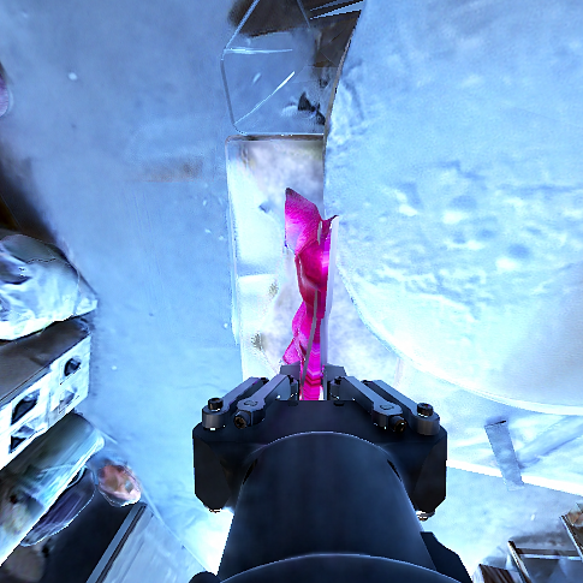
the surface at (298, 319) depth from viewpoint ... 237 millimetres
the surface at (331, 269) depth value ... 167 millimetres
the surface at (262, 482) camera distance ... 74 millimetres
